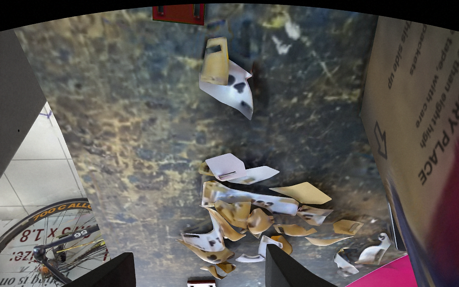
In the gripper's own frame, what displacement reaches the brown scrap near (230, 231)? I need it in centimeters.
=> right by 1.0 cm, down by 9.2 cm, forward by 16.8 cm
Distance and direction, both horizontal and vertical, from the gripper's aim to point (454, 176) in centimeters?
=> right by 9.4 cm, up by 2.0 cm
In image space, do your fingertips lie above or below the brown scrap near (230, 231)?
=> below
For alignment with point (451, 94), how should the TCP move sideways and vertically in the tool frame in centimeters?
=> right by 9.3 cm, up by 4.8 cm
